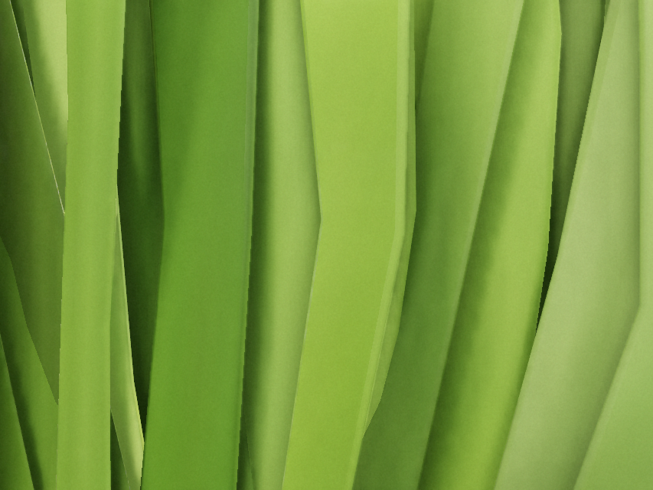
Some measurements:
I'd like the distance from the camera to the surface at column 543, row 341. Answer in centimetres. Just the number.
6.1
I'd like the distance from the camera to the surface at column 567, row 410. Answer in centimetres. Just the number.
6.0
Is the gap between the camera and the surface at column 426, row 151 smaller than 3 cm?
No
Estimate the distance that separates the surface at column 382, row 181 and the surface at column 277, row 215. Answer in centimetres. Just the number.
1.4
